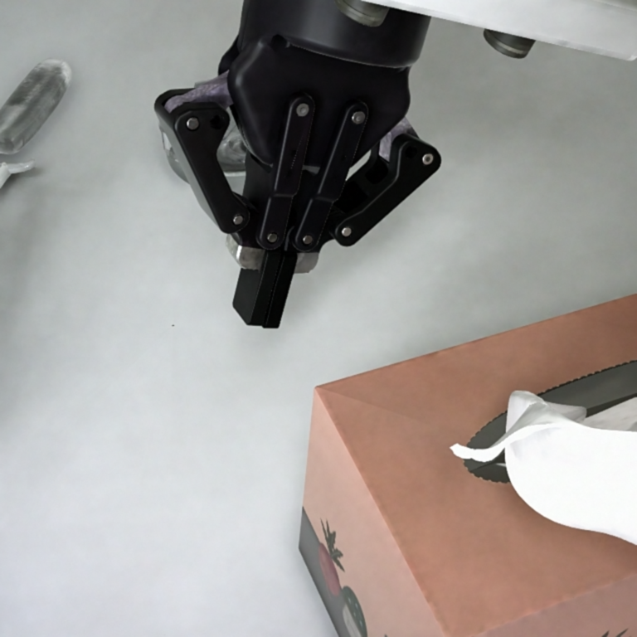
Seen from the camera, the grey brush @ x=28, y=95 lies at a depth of 718 millimetres.
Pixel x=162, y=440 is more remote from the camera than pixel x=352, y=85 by 100 millimetres.
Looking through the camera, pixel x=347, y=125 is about 465 millimetres away.
